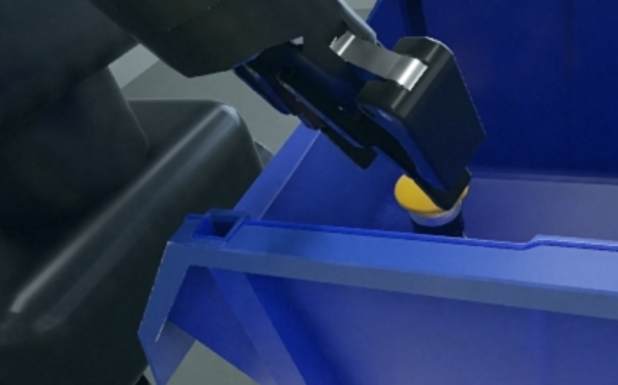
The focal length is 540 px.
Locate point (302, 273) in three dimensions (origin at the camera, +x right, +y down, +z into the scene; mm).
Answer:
(-1, 25, 174)

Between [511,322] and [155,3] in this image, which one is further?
[511,322]

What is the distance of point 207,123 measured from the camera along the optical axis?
0.476m

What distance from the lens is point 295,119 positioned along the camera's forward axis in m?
2.107

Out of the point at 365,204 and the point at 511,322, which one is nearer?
the point at 511,322

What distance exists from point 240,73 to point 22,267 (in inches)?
8.14

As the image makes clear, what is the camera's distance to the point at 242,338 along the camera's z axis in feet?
0.850

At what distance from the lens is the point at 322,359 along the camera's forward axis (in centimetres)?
24.0

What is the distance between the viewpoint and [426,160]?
17.2cm

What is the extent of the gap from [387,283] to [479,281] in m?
0.029

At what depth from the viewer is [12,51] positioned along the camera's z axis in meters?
0.321

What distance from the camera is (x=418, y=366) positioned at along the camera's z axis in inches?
8.51

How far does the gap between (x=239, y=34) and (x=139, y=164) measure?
0.295m

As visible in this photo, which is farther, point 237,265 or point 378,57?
point 237,265

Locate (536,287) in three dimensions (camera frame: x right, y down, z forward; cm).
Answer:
(6.0, 2.5, 13.5)

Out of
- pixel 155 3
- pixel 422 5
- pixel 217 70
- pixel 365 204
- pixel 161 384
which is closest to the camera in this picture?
pixel 155 3

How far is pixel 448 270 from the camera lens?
14.7 centimetres

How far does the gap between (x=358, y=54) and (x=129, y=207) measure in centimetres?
28.5

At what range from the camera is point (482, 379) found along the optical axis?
205 mm

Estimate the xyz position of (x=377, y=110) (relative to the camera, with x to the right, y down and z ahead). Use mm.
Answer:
(21, -25, 160)

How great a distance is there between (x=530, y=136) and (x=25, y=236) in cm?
35.0

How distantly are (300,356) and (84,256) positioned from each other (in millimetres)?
210

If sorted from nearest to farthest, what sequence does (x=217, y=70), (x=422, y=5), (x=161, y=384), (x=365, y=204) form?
(x=217, y=70) < (x=161, y=384) < (x=422, y=5) < (x=365, y=204)
